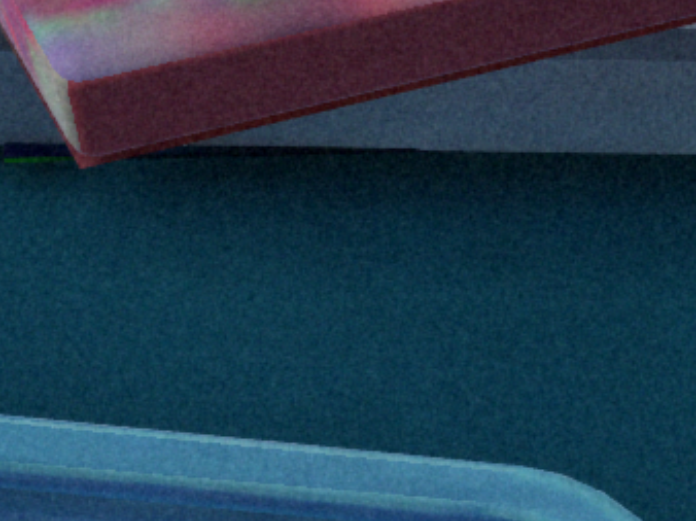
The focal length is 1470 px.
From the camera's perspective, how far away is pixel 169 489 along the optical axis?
228mm

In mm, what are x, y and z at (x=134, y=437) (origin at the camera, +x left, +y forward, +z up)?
(32, 225, -27)

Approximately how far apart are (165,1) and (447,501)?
5.53 inches

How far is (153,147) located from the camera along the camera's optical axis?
102mm

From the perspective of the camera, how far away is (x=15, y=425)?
0.740 feet

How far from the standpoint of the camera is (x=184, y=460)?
224 mm

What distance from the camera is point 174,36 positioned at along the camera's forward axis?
9.4cm

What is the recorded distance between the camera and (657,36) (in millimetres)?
270

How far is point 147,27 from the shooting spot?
0.094m

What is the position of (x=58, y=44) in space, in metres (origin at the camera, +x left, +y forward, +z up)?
(0.018, 0.094, 0.014)

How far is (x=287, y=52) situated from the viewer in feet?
0.317

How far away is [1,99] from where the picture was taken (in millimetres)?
332

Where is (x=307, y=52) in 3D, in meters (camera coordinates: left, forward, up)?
(0.003, 0.097, 0.014)
